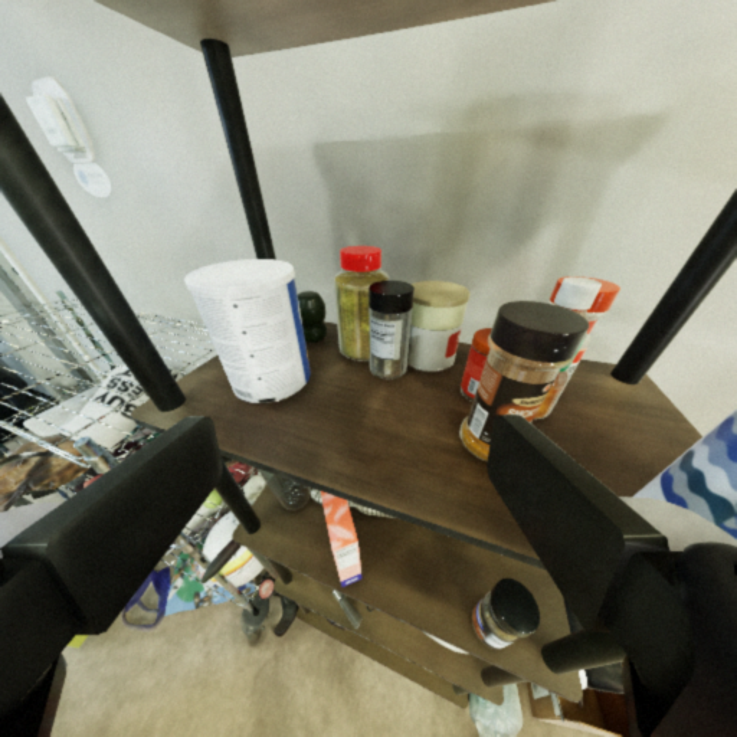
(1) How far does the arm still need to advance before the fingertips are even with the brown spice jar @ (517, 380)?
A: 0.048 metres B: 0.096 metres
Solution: B
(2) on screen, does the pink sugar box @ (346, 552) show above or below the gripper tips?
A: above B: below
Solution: B
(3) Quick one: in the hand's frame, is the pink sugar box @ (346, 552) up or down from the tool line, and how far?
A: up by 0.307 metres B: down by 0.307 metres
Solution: B
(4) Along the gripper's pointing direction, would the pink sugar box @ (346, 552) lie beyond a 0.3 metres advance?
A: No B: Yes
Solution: A
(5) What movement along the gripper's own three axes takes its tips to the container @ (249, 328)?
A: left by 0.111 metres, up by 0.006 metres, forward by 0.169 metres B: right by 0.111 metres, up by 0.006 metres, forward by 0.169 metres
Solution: A
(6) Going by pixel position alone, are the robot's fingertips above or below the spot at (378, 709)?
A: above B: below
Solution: A
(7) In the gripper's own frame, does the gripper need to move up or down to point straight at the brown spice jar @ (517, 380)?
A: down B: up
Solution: A
